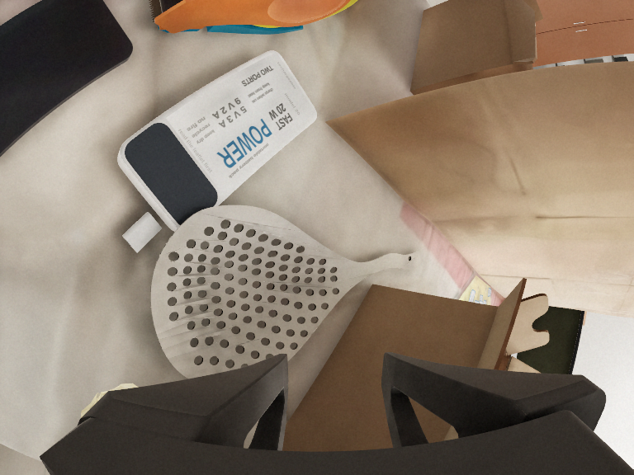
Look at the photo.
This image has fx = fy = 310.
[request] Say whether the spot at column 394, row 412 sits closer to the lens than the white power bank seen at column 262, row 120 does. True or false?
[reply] True
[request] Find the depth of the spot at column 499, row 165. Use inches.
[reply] Depth: 9.5in.
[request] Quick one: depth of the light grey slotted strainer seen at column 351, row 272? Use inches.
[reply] 11.3in or so.
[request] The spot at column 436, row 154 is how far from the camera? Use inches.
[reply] The spot at column 436, row 154 sits about 10.3in away.
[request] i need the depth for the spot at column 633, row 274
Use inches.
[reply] Around 11.1in.
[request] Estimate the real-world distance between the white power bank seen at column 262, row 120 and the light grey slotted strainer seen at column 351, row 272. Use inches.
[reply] 6.1in
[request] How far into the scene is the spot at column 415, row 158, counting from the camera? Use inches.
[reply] It's about 11.0in away.
